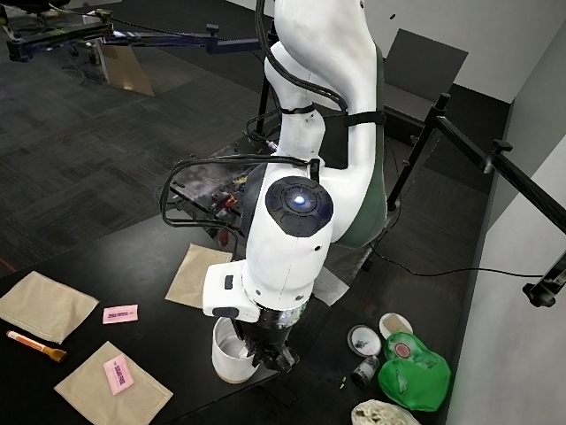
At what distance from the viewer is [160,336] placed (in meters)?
0.70

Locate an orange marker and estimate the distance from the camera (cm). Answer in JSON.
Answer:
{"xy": [28, 342], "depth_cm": 63.9}

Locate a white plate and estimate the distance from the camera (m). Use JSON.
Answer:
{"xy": [362, 343], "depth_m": 1.861}

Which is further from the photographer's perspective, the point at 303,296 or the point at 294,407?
the point at 294,407

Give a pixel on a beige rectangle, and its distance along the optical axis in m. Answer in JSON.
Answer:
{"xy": [88, 378], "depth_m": 0.623}

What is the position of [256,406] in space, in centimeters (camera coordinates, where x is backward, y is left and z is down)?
(-155.6, 11.4, 84.8)

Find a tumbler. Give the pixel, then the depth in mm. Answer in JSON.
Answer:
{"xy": [370, 365], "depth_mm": 1714}

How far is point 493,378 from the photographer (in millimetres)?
1331

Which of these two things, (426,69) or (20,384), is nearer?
(20,384)

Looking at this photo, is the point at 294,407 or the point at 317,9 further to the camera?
the point at 294,407

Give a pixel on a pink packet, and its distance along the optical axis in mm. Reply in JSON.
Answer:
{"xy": [126, 311], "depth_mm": 723}

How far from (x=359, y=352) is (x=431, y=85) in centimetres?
132.4

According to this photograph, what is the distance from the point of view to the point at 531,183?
698mm

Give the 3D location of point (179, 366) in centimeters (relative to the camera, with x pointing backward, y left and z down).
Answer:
(-66.8, 19.5, 28.8)

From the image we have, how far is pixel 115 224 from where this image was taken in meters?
2.17

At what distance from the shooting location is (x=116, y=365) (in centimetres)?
64.3

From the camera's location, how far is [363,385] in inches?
66.71

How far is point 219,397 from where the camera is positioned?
64.2 cm

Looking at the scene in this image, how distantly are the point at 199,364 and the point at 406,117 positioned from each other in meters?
1.22

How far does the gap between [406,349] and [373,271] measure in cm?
54.3

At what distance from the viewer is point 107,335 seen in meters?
0.69

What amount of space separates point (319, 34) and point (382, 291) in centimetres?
195.3

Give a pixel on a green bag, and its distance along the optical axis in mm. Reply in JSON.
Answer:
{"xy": [419, 382], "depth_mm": 1605}
